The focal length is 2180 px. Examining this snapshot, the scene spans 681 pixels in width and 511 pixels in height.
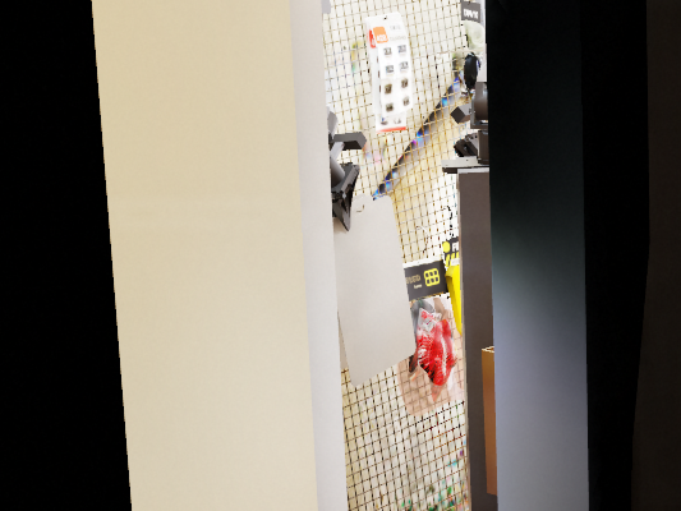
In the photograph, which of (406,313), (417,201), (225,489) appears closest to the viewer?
(225,489)

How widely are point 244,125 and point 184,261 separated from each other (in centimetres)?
22.1

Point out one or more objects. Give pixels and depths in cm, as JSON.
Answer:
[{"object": "flat white panel", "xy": [391, 337], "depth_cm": 450.1}]

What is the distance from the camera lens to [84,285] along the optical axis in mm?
3696

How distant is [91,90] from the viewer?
357.4 cm

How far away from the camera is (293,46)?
3.247 m

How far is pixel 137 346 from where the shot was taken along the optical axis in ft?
10.097

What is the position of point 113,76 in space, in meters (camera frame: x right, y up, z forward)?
(-0.310, 0.245, 2.977)

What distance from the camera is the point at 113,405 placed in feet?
12.185

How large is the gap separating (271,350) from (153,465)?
27.4 cm

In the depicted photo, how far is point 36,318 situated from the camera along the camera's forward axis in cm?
380.8

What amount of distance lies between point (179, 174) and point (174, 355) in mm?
262

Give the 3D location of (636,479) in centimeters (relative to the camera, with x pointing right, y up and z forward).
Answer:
(46.9, -35.5, 345.0)

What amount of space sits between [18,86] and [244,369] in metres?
0.760

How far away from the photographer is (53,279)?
3.752 meters

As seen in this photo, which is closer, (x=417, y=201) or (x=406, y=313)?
(x=406, y=313)

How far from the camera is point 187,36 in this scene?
3070 mm

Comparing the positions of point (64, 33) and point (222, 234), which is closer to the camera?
point (222, 234)
